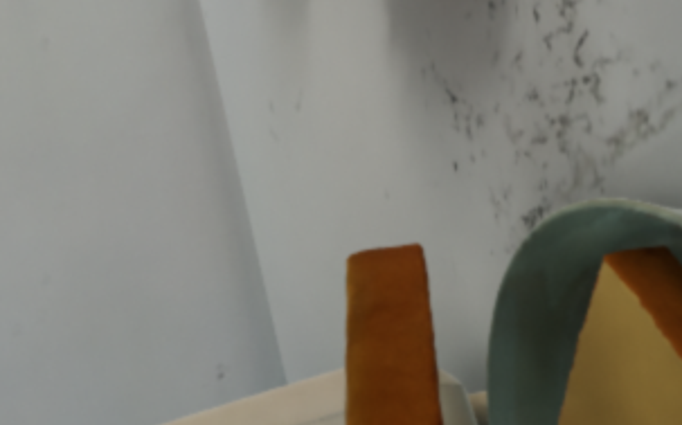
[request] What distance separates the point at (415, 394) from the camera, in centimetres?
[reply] 18.2 centimetres or so.
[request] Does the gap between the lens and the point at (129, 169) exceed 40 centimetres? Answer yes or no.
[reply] yes
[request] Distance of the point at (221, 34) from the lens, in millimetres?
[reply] Roughly 645 millimetres from the viewpoint.
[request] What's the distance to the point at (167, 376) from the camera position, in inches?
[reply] The depth is 26.7 inches.
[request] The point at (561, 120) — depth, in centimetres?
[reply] The depth is 26.9 centimetres.
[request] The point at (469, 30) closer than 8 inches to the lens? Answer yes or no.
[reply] no
